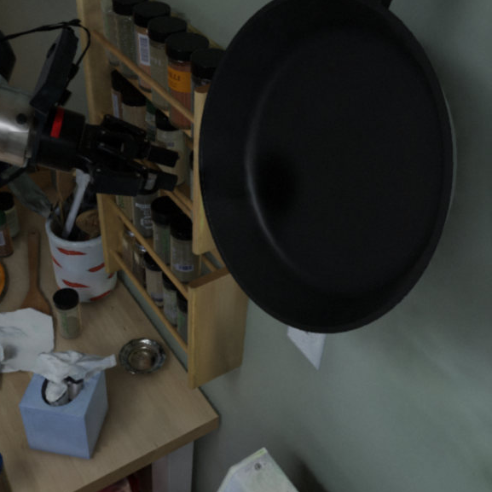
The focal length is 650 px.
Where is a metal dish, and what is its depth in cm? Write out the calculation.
Pixel: (134, 360)
Edge pixels: (118, 355), (165, 355)
Size in the image = 165 − 118 = 47 px
Actual size ≈ 9.3 cm
Depth = focal length × actual size ÷ size in the image = 650 × 9.3 ÷ 47 = 128.6 cm
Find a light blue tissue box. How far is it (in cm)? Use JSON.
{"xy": [67, 412], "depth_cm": 106.5}
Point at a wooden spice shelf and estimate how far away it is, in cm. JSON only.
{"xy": [226, 315], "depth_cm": 96.1}
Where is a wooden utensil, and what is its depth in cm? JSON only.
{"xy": [36, 294], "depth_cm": 142.1}
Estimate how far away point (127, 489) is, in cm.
118.9
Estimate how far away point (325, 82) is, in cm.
54.5
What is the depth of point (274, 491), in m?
0.86
